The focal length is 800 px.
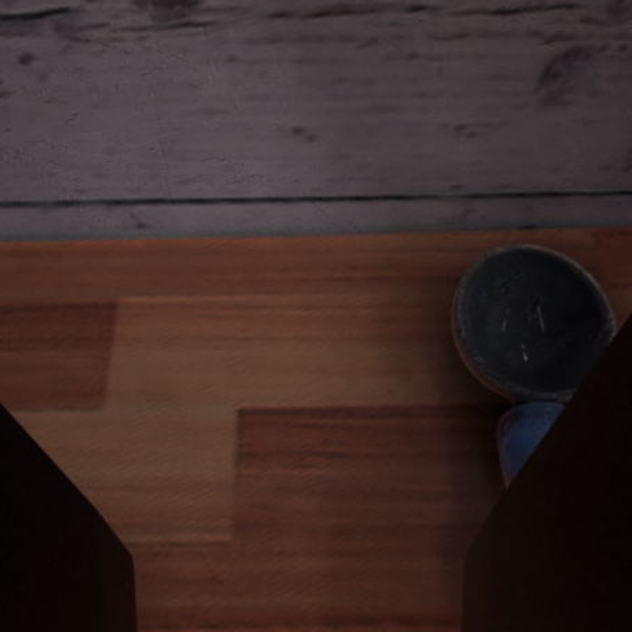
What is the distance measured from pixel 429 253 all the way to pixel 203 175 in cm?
6.0

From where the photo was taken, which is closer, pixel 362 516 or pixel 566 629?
pixel 566 629

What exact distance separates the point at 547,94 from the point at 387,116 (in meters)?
0.034

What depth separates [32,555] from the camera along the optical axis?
0.067 meters

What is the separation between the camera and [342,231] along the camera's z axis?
20.7 cm

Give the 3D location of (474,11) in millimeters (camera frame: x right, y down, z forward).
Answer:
(29, -57, 150)

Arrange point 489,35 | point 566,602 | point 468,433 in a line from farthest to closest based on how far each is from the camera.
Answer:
point 468,433 → point 489,35 → point 566,602

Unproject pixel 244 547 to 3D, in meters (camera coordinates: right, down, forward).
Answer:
(-0.015, 0.049, 0.168)

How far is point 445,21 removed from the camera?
0.152m

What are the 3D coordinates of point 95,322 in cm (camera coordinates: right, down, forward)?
(-5.4, 0.2, 19.7)

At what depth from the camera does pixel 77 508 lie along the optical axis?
7.8 centimetres

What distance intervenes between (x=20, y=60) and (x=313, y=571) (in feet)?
0.388

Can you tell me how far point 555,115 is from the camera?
0.173 meters

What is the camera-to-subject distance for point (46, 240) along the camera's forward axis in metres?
0.210

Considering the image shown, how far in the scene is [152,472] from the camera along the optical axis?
6.97 inches

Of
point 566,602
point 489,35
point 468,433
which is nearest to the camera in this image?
point 566,602

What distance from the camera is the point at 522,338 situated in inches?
7.49

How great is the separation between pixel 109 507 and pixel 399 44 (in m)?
0.113

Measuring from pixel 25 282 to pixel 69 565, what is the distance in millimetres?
142

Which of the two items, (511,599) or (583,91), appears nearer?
(511,599)

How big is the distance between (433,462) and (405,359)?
2.6 cm

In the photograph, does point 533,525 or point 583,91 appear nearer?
point 533,525

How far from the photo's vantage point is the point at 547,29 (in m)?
0.154
